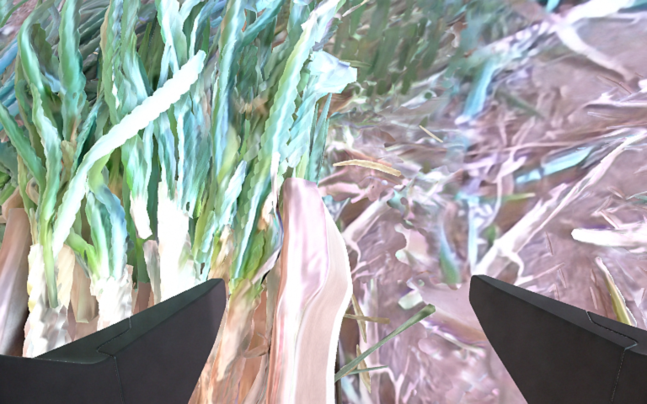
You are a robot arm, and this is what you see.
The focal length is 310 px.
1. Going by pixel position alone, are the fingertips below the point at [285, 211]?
Yes.
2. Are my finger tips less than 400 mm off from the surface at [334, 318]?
Yes
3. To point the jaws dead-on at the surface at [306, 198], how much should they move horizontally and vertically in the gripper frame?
Slide 21 mm to the left and 3 mm up.
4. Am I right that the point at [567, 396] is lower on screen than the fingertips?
Yes.
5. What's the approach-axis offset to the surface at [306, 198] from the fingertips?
Roughly 136 mm.
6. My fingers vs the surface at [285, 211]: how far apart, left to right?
38 mm to the left, approximately.
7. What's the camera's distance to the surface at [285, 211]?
The surface at [285, 211] sits about 244 mm away.
